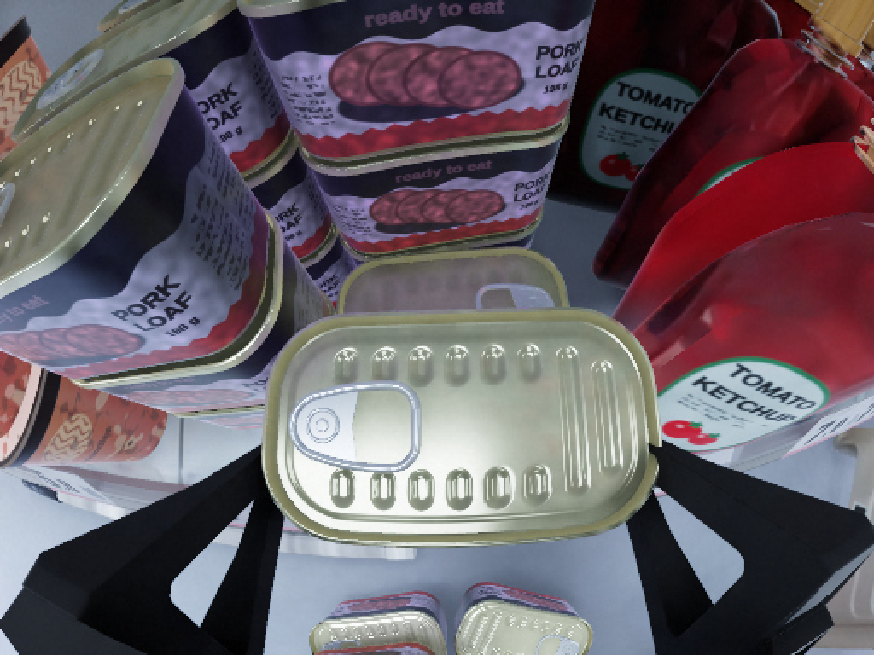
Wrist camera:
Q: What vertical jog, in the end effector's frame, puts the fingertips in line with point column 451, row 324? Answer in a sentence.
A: For the arm to point straight at point column 451, row 324, its up/down shift in the end effector's frame is 3.6 cm up.
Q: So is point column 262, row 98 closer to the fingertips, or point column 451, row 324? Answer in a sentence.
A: Point column 451, row 324 sits closer.
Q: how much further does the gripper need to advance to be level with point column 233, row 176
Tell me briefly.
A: 1.0 cm or so.
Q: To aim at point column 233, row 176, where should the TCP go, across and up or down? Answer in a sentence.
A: Move 5.4 cm to the left and 7.6 cm up to align with point column 233, row 176.
